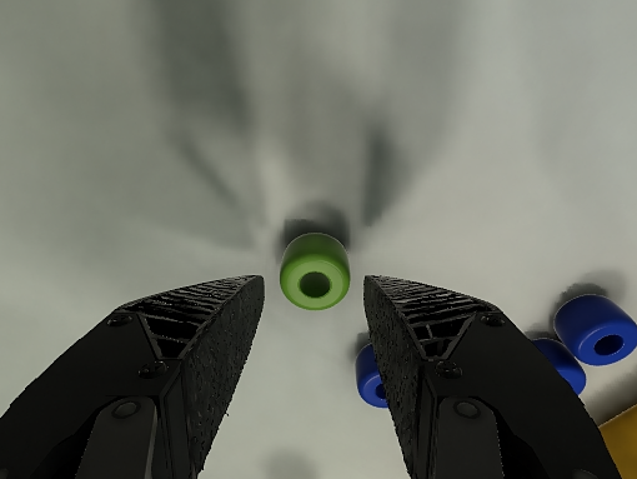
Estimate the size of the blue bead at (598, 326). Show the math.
Actual span ≈ 2.8 cm
Opposite edges: (572, 353), (619, 306)
Span in pixels = sqrt((619 - 572)^2 + (353 - 306)^2) = 66 px
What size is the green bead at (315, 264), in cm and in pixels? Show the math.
Actual span ≈ 3.0 cm
Opposite edges: (315, 232), (315, 309)
Span in pixels = 309 - 232 = 77 px
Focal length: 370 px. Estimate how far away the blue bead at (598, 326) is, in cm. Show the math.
Distance from the camera = focal length * actual span / span in pixels = 370 * 2.8 / 66 = 15.7 cm
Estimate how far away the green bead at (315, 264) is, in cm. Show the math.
Distance from the camera = focal length * actual span / span in pixels = 370 * 3.0 / 77 = 14.4 cm
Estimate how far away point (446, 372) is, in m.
0.064
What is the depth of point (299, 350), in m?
0.185
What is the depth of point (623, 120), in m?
0.133
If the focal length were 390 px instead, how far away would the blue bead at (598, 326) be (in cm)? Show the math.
Distance from the camera = focal length * actual span / span in pixels = 390 * 2.8 / 66 = 16.5 cm
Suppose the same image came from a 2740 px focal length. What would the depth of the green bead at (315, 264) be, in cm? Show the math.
Distance from the camera = focal length * actual span / span in pixels = 2740 * 3.0 / 77 = 106.8 cm
